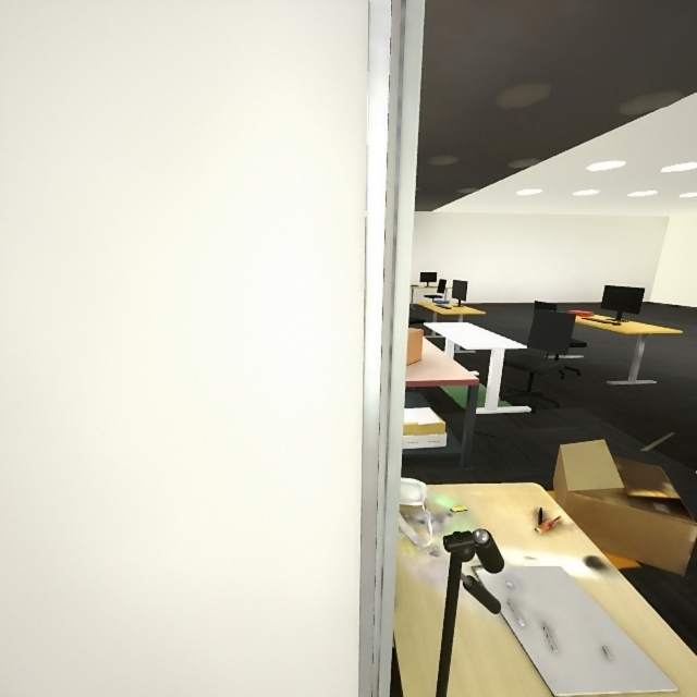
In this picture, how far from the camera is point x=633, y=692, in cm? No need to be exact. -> About 67cm
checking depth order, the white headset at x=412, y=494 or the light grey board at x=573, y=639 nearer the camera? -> The light grey board
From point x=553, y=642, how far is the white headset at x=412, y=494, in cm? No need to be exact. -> About 51cm
